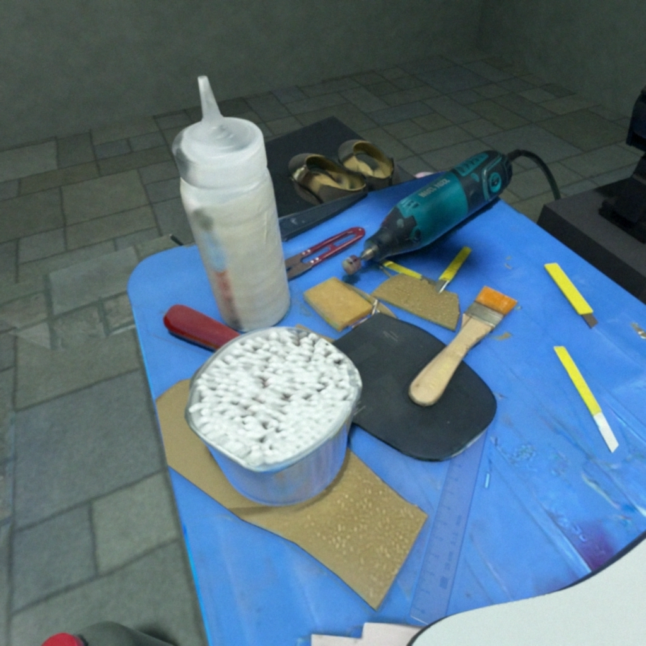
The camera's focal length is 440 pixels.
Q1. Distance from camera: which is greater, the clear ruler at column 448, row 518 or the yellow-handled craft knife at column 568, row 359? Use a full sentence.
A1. Between the clear ruler at column 448, row 518 and the yellow-handled craft knife at column 568, row 359, the greater distance from the camera belongs to the yellow-handled craft knife.

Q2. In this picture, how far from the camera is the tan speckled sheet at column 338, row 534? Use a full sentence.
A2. From the lens, the tan speckled sheet at column 338, row 534 is about 268 mm away.

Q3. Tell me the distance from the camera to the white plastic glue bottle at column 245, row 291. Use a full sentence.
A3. Seen from the camera, the white plastic glue bottle at column 245, row 291 lies at a depth of 346 mm.

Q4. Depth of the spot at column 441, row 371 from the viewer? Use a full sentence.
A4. The spot at column 441, row 371 lies at roughly 336 mm from the camera.

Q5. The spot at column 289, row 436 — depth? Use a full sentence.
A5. Along the camera's viewing axis, the spot at column 289, row 436 is 236 mm out.

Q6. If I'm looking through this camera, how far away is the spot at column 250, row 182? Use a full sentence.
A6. The z-distance from the camera to the spot at column 250, row 182 is 290 mm.

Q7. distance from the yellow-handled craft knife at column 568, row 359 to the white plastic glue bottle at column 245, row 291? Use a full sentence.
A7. From the yellow-handled craft knife at column 568, row 359 to the white plastic glue bottle at column 245, row 291 it is 259 mm.

